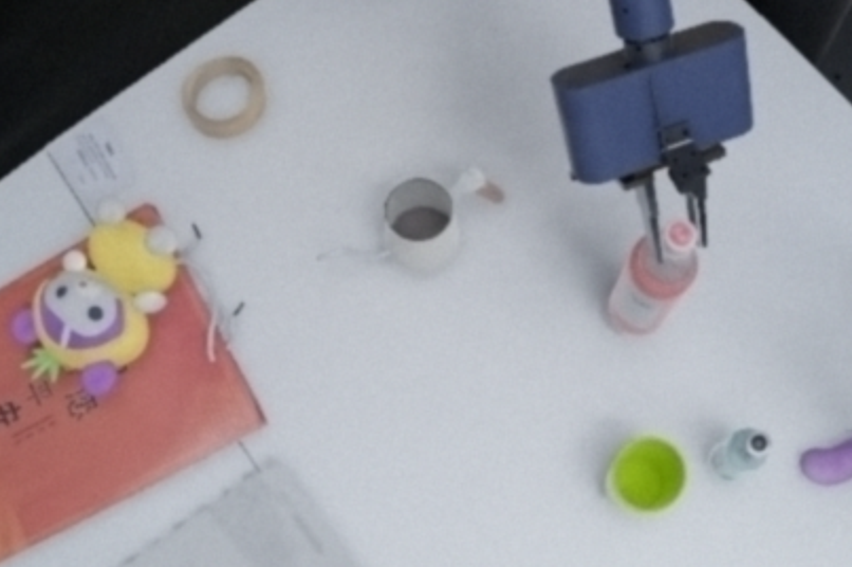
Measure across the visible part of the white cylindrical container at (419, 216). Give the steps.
Real size ≈ 9.4 cm
Edge pixels: (387, 199), (445, 263)
Apparent size = sqrt((445 - 387)^2 + (263 - 199)^2) = 86 px
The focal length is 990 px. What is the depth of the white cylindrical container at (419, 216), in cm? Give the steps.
Depth = focal length * real size / apparent size = 990 * 9.4 / 86 = 108.2 cm
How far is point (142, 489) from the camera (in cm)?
101.4
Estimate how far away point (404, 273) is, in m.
1.065
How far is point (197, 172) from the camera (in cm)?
115.7
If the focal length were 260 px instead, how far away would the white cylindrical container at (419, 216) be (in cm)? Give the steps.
Depth = focal length * real size / apparent size = 260 * 9.4 / 86 = 28.4 cm
